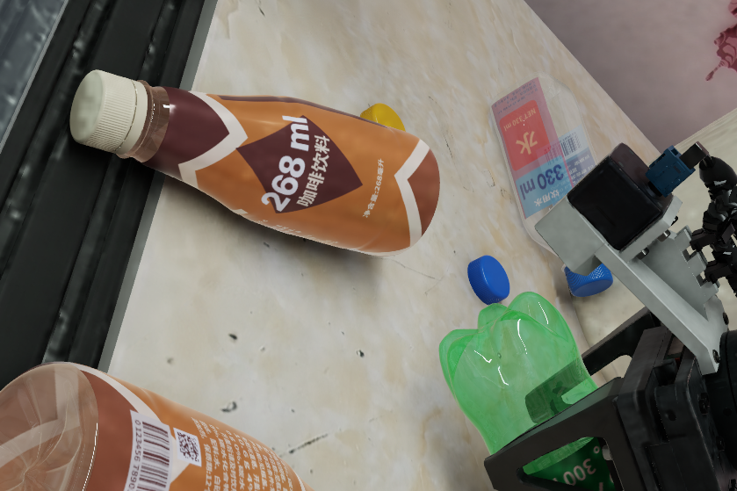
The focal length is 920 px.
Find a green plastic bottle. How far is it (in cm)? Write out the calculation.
Pixel: (525, 386)
Edge pixels: (455, 401), (570, 329)
Apparent span = √((570 - 455)² + (401 - 329)²) = 136 px
Real span ≈ 6.0 cm
Depth = focal length · real span / apparent span = 920 · 6.0 / 136 = 40.6 cm
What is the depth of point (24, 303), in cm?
30.3
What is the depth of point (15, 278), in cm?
30.4
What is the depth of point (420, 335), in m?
0.478
